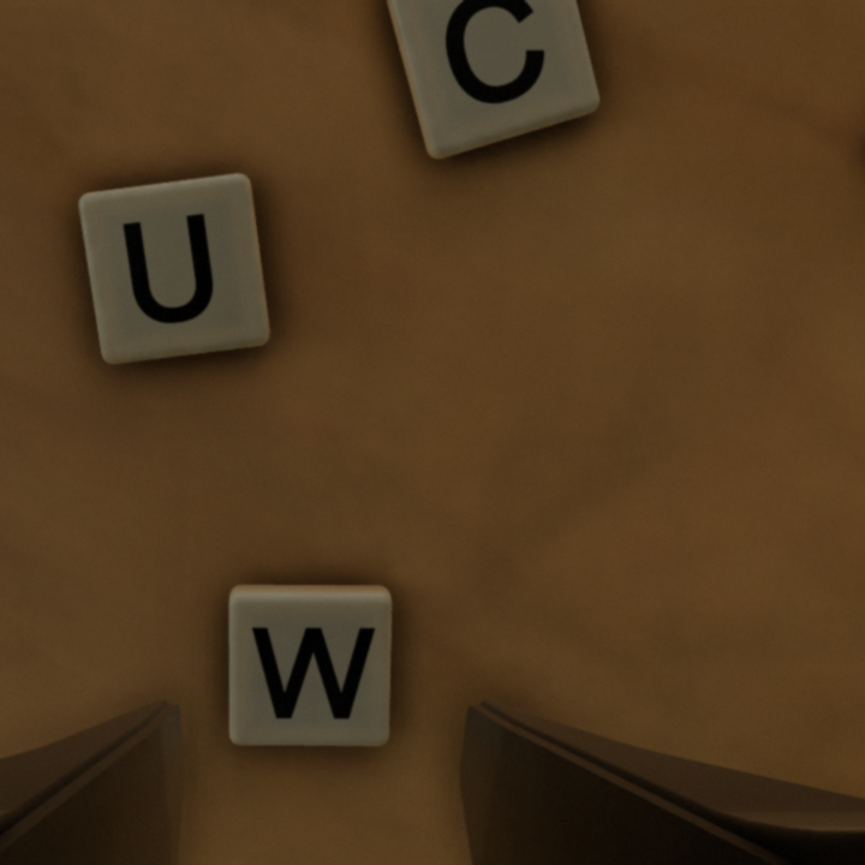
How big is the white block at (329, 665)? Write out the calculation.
Actual size ≈ 1.9 cm
Endpoints: (229, 665), (390, 665)
Size in the image = 390 - 229 = 161 px
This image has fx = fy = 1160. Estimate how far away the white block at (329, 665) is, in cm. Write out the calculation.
Distance from the camera = focal length * actual size / size in the image = 1160 * 1.9 / 161 = 13.7 cm
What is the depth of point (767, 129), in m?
0.127
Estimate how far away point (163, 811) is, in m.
0.104
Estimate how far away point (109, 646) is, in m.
0.138
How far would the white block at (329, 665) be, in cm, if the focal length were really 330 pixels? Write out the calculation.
Distance from the camera = focal length * actual size / size in the image = 330 * 1.9 / 161 = 3.9 cm
